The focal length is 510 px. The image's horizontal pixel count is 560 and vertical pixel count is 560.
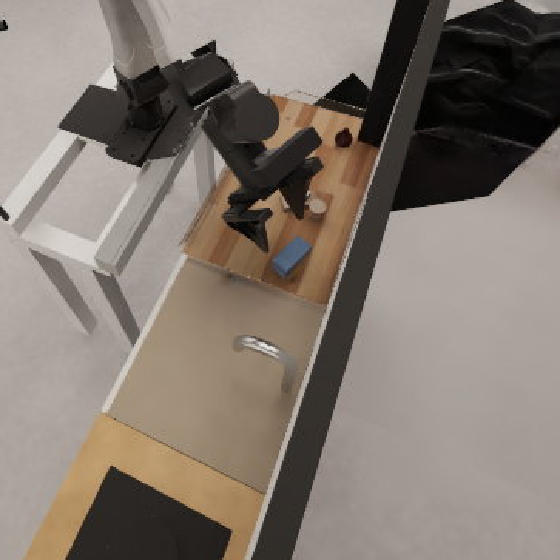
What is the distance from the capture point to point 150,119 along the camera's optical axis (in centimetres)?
84.5

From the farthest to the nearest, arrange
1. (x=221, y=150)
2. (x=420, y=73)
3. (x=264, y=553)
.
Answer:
(x=221, y=150) > (x=420, y=73) > (x=264, y=553)

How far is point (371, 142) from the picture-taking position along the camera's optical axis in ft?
3.033

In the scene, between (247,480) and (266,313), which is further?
(266,313)

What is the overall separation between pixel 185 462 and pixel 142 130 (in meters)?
0.538

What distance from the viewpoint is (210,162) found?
1.297 metres

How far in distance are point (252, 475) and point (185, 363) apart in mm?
165

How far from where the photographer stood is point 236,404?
73.1 centimetres

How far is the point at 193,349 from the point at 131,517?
0.216 meters

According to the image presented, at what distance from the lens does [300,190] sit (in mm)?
712

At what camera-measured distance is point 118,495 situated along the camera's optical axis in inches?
26.45

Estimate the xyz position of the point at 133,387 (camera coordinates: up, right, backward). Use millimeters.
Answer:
(-147, -206, -728)

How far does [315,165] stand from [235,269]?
0.232 metres

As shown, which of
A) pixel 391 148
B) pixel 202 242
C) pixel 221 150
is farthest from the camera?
pixel 202 242

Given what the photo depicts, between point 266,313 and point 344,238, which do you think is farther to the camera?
point 344,238

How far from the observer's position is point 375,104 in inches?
32.99

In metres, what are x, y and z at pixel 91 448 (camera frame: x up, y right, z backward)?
(-0.217, -0.249, -0.693)

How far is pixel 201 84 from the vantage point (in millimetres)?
594

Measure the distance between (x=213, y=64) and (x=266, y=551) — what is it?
0.510m

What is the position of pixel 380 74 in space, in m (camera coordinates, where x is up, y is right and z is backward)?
(0.321, 0.159, -0.776)

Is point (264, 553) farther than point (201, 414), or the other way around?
point (201, 414)

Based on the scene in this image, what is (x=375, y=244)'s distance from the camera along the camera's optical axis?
38.1cm

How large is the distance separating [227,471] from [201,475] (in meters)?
0.034
